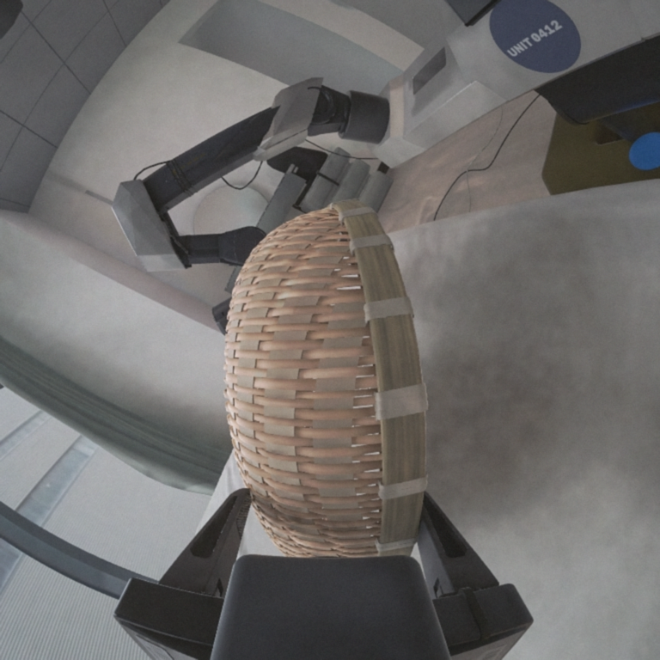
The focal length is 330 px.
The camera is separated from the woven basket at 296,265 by 0.138 m.
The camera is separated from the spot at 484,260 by 0.336 m.
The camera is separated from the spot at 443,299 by 0.375 m.
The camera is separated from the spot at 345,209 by 0.160 m.
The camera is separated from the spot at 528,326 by 0.242 m.
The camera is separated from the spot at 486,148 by 1.217 m.
